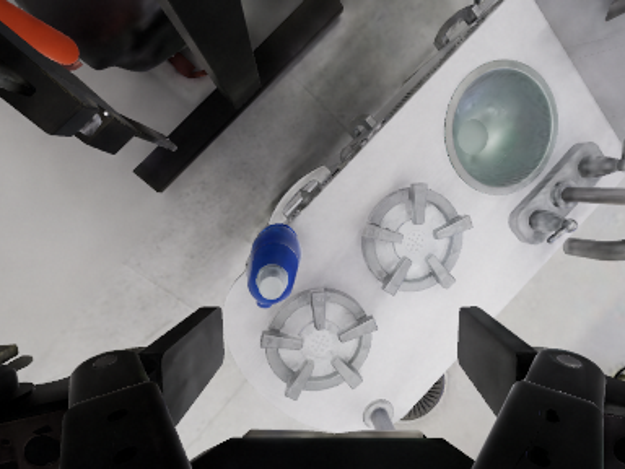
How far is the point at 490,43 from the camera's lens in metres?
0.343

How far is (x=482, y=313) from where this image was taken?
0.308 ft

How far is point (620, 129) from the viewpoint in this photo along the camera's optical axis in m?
0.367

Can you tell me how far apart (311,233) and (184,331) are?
27.3 centimetres

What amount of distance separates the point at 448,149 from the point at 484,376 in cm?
33.0

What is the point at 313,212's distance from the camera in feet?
1.169

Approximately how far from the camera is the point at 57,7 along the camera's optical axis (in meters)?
0.428

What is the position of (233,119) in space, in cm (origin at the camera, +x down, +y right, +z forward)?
(-26.5, -17.4, 73.1)

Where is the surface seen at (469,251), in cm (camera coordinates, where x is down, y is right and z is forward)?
(2.3, 21.3, 38.4)

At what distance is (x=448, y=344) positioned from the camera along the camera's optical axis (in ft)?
1.325

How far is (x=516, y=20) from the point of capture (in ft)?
1.119

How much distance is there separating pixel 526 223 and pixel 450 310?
15.3cm

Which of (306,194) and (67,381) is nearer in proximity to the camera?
(67,381)

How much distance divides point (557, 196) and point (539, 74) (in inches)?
6.15

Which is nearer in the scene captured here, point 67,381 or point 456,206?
point 67,381

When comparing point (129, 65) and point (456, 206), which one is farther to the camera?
point (129, 65)

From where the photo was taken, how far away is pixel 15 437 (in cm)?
6.3
